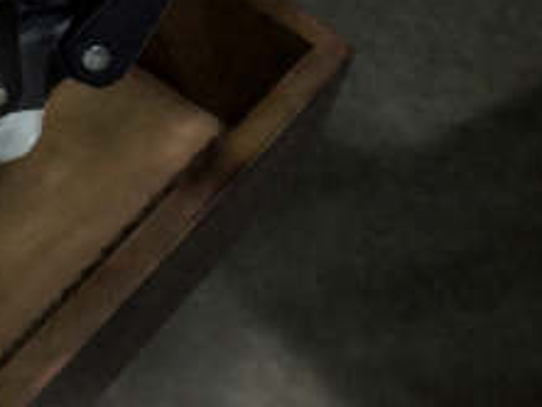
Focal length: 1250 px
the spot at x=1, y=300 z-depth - 11.5 inches
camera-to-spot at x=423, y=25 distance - 58.4 inches
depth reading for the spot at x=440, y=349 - 47.3 inches
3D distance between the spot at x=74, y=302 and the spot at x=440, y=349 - 38.5 inches
